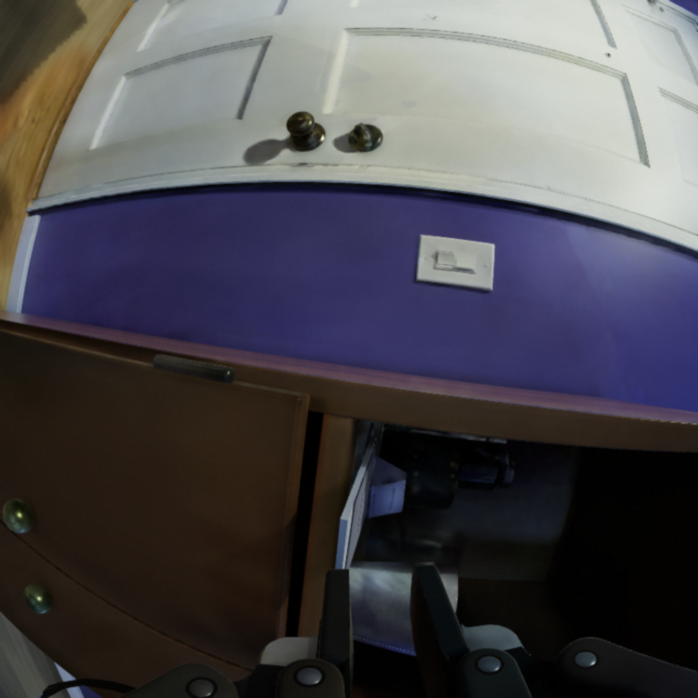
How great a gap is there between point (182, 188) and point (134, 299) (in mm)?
248

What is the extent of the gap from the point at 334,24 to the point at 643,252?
829 millimetres

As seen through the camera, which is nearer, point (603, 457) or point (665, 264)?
point (603, 457)

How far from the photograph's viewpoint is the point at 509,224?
0.542 meters

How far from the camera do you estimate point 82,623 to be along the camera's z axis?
0.554 ft

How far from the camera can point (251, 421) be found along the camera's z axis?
0.147 m

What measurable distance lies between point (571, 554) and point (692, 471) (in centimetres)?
30.2

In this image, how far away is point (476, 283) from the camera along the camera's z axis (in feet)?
1.779

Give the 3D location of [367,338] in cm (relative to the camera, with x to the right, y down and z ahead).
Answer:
(3.0, -1.7, 57.5)

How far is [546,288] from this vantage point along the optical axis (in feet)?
1.738

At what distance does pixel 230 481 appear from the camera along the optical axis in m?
0.148

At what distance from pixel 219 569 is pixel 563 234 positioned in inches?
25.59

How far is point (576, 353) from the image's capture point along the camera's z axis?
0.518m

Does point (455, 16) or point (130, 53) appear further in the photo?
point (130, 53)

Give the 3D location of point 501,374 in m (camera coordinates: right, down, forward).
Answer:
(0.241, 0.041, 0.539)

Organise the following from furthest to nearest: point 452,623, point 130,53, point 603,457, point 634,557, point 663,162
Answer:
point 130,53 → point 663,162 → point 603,457 → point 634,557 → point 452,623

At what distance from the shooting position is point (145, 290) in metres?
0.649
